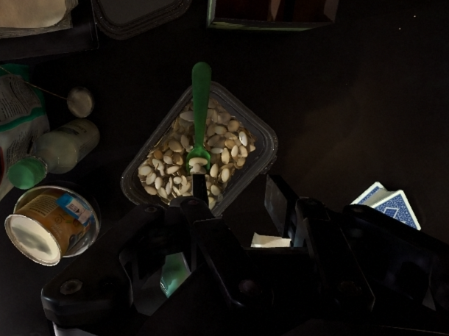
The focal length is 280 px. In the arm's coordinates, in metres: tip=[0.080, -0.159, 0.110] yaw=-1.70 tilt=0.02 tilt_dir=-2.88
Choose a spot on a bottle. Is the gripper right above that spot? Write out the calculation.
Bottle: pixel (66, 139)
Where the gripper would land: (209, 123)
Error right in the image ≈ -0.162 m
Error up in the image ≈ -0.007 m
Image right, in the arm's axes = (cos(yaw), sin(yaw)) = (cos(-1.70), sin(-1.70)) = (-0.129, -0.992)
Image up, in the arm's axes = (-sin(yaw), cos(yaw)) = (0.992, -0.129)
Move = error right × image right + error up × image up = -0.162 × (-0.129, -0.992) + (-0.007) × (0.992, -0.129) = (0.014, 0.162) m
Target = tip + move = (0.080, -0.159) + (0.014, 0.162) = (0.094, 0.003) m
Length of the move = √(0.014² + 0.162²) = 0.163 m
Lined up (within 0.02 m)? 0.163 ≥ 0.02, so no
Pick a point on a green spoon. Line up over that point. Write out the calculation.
Green spoon: pixel (200, 84)
Where the gripper would land: (209, 123)
Error right in the image ≈ -0.015 m
Error up in the image ≈ 0.051 m
Image right, in the arm's axes = (cos(yaw), sin(yaw)) = (cos(-1.70), sin(-1.70)) = (-0.129, -0.992)
Image up, in the arm's axes = (-sin(yaw), cos(yaw)) = (0.992, -0.129)
Move = error right × image right + error up × image up = -0.015 × (-0.129, -0.992) + 0.051 × (0.992, -0.129) = (0.053, 0.008) m
Target = tip + move = (0.080, -0.159) + (0.053, 0.008) = (0.133, -0.151) m
Length of the move = √(0.053² + 0.008²) = 0.054 m
Already lined up (within 0.02 m)? 0.054 ≥ 0.02, so no
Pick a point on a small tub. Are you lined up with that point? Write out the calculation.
Small tub: pixel (67, 226)
Where the gripper would land: (209, 123)
Error right in the image ≈ -0.182 m
Error up in the image ≈ -0.125 m
Image right, in the arm's axes = (cos(yaw), sin(yaw)) = (cos(-1.70), sin(-1.70)) = (-0.129, -0.992)
Image up, in the arm's axes = (-sin(yaw), cos(yaw)) = (0.992, -0.129)
Move = error right × image right + error up × image up = -0.182 × (-0.129, -0.992) + (-0.125) × (0.992, -0.129) = (-0.101, 0.197) m
Target = tip + move = (0.080, -0.159) + (-0.101, 0.197) = (-0.021, 0.038) m
Length of the move = √((-0.101)² + 0.197²) = 0.221 m
Lined up (within 0.02 m)? 0.221 ≥ 0.02, so no
